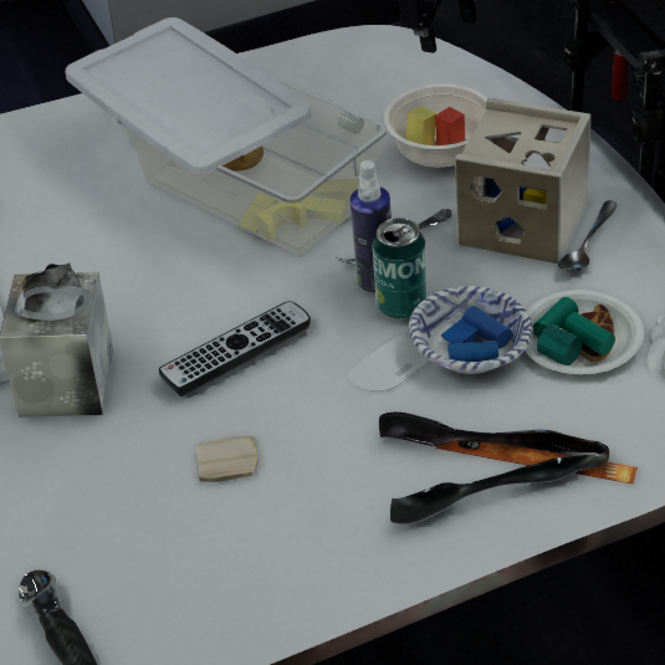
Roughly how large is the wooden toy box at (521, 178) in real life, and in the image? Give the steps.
Physical size ≈ 19.8 cm
Edges: (509, 254), (534, 104)
Size in the image = √((534 − 509)² + (254 − 104)²) = 152 px
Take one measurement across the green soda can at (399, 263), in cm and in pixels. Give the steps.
Physical size ≈ 12.9 cm
Edges: (398, 217), (401, 319)
Size in the image = √((401 − 398)² + (319 − 217)²) = 102 px
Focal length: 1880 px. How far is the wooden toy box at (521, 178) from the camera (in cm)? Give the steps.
Depth = focal length × physical size / size in the image = 1880 × 19.8 / 152 = 244.9 cm
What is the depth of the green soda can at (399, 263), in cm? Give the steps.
Depth = focal length × physical size / size in the image = 1880 × 12.9 / 102 = 237.8 cm
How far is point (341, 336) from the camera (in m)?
2.36
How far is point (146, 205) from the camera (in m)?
2.59
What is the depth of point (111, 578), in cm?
208.3
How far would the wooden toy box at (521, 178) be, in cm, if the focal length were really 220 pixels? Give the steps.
Depth = focal length × physical size / size in the image = 220 × 19.8 / 152 = 28.7 cm
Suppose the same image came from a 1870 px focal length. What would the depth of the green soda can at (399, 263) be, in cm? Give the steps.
Depth = focal length × physical size / size in the image = 1870 × 12.9 / 102 = 236.5 cm
